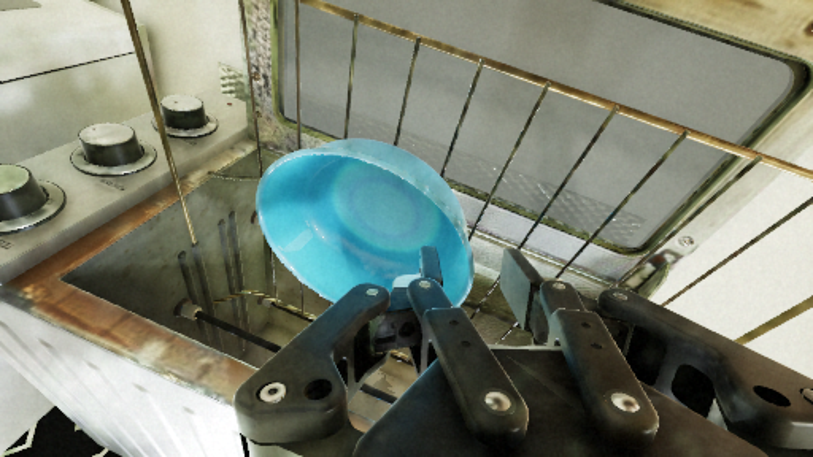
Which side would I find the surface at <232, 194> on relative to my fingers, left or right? left
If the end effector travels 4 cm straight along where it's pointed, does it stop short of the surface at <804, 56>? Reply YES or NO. NO
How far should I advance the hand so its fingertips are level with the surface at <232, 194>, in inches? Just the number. 5.1
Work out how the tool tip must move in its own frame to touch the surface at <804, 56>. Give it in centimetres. right by 16.0, up by 9.6, forward by 2.7
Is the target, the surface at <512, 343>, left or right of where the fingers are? right
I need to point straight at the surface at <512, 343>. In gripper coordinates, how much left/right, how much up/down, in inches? right by 3.1, down by 6.1
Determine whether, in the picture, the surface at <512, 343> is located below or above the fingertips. below
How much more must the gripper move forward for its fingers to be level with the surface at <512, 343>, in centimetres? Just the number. 14.3
